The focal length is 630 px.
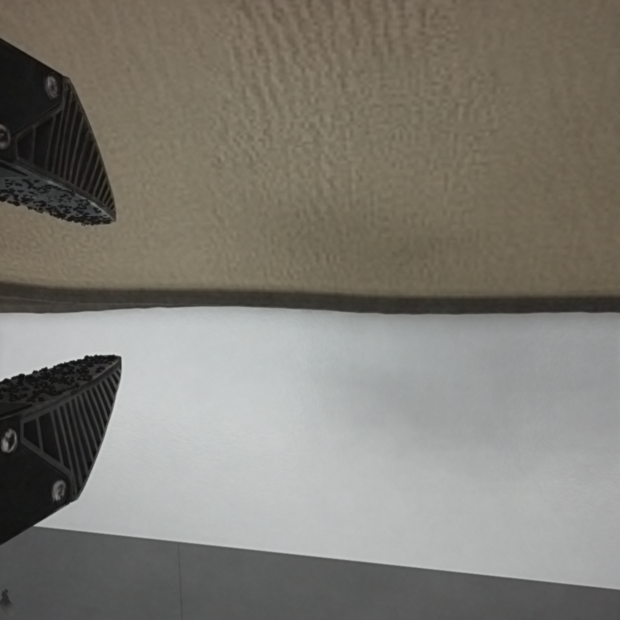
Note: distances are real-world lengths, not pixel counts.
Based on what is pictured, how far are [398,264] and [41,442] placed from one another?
0.18 metres

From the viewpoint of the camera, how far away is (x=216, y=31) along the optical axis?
24.6 cm

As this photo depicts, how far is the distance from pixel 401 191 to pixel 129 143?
119 mm

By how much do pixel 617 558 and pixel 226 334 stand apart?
0.839 ft

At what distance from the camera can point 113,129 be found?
27.3 centimetres

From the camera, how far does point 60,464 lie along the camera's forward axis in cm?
15.0

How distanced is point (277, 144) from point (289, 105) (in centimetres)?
1.7

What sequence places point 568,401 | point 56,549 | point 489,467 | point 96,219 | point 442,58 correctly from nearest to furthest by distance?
point 96,219 < point 442,58 < point 568,401 < point 489,467 < point 56,549

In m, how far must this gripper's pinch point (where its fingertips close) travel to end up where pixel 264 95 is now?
0.11

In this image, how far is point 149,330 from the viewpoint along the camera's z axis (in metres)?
0.33

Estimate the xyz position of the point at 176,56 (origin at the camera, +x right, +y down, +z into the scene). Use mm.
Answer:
(-53, -101, 254)

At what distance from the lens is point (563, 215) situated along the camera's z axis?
26.5 centimetres

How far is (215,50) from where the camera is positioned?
251 millimetres

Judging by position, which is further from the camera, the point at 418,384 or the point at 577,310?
the point at 418,384

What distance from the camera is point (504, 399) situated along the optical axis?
1.054 feet

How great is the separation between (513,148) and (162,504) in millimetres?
281

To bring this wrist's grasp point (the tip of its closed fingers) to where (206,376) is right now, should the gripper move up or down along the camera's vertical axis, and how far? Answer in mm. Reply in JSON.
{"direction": "down", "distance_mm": 42}

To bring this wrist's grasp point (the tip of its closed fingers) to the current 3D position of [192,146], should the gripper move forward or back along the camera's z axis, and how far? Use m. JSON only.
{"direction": "forward", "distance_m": 0.069}

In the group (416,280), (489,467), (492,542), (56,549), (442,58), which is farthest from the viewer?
(56,549)

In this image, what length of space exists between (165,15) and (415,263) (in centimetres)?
14.3

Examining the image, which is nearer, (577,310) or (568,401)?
(577,310)

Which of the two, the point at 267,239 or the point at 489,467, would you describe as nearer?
the point at 267,239

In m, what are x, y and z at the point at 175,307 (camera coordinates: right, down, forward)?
(-0.067, -0.001, 0.315)

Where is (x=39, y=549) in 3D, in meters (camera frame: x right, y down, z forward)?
(-0.692, 0.613, 1.621)

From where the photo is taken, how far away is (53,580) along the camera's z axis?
1.67m

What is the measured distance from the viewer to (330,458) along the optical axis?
352 mm

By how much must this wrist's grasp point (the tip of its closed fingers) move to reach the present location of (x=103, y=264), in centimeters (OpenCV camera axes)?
(-3.2, -1.5, 9.7)
